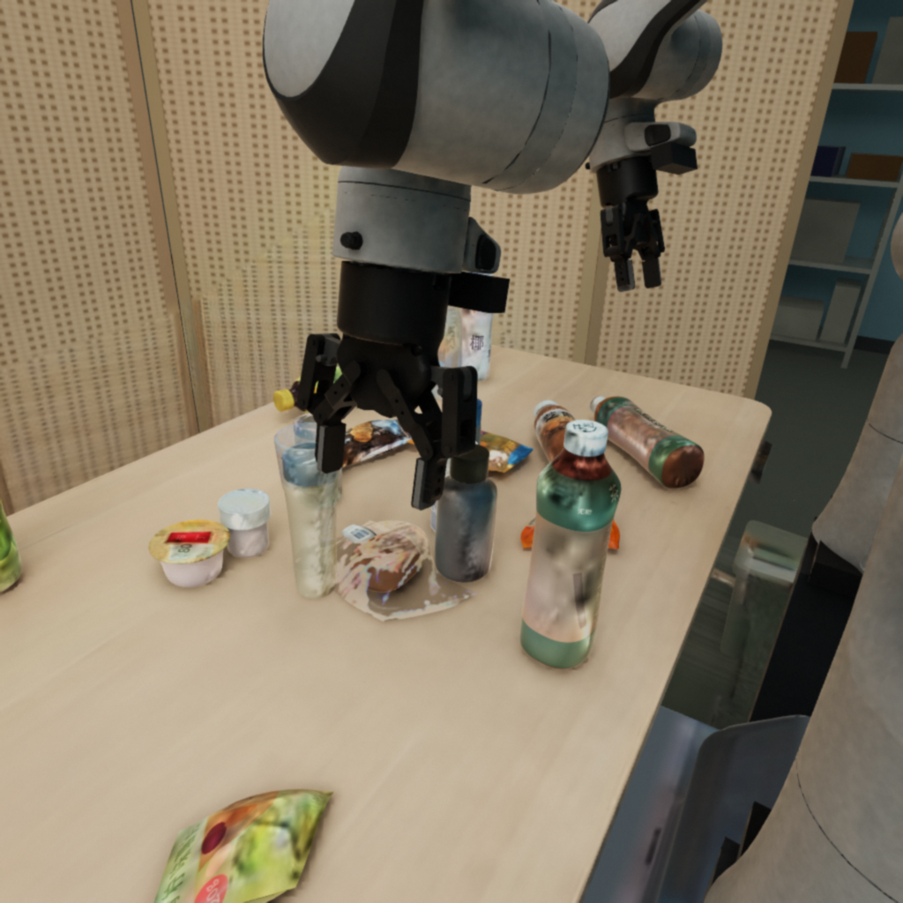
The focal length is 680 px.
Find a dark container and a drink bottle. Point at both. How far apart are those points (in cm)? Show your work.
Dark container: pixel (456, 511), depth ≈ 64.6 cm
Drink bottle: pixel (556, 577), depth ≈ 53.9 cm
Difference in the image plane ≈ 9.0 cm
Depth difference = 64.6 - 53.9 = 10.7 cm
Straight-line distance = √(difference in the image plane² + depth difference²) = √(9.0² + 10.7²) = 14.0 cm
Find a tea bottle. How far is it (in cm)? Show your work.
Pixel: (670, 458)
Edges: (635, 459), (659, 423)
Apparent size = √((659 - 635)² + (459 - 423)²) = 43 px
Physical size ≈ 5.8 cm
Depth = focal length × physical size / apparent size = 680 × 5.8 / 43 = 91.7 cm
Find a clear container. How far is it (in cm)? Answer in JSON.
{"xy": [307, 541], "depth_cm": 61.6}
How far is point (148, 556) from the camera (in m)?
0.700
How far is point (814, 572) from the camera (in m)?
0.706
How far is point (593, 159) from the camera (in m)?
0.872
